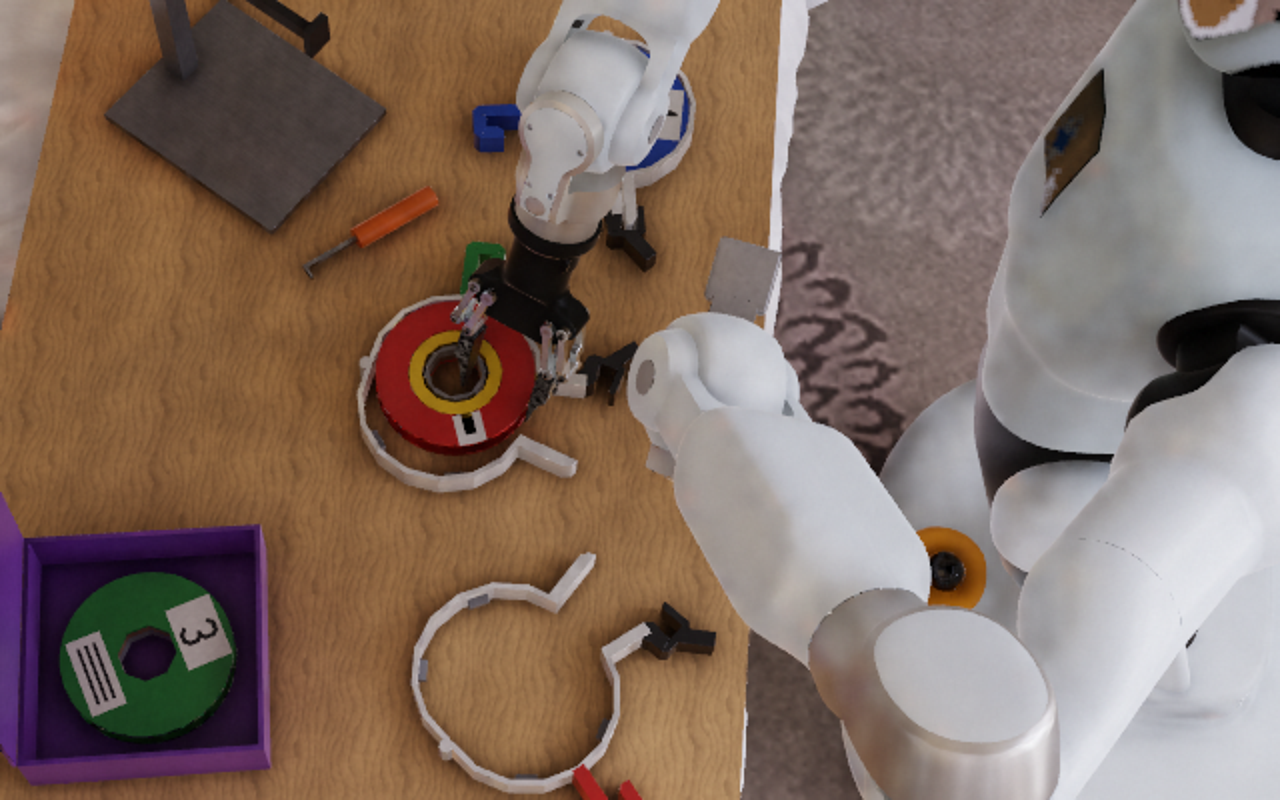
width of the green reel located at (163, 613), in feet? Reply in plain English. Edge to edge, the green reel located at (163, 613) spans 0.4 feet.
